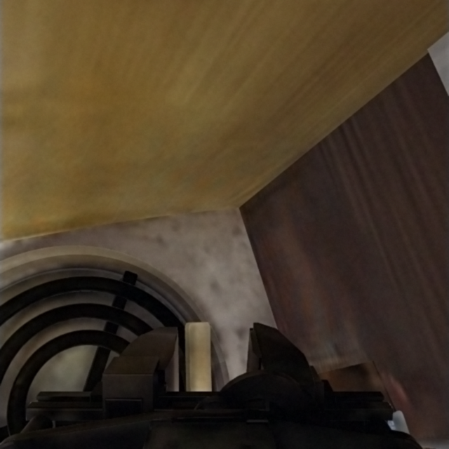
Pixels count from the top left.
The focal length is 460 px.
Q: Before approaching pixel x=52, y=314, how far must I move horizontally and vertically to be lined up? A rough figure will do. Don't use digits.
A: left by six centimetres; up by one centimetre
Q: Before approaching pixel x=46, y=244, how far must I move horizontally and vertically to be lined up? A rough figure will do. Don't use digits.
A: left by eight centimetres; up by four centimetres
Q: By how much should the gripper move forward to bring its tips level with pixel x=213, y=282? A rough figure will do. Don't use digits.
A: seven centimetres
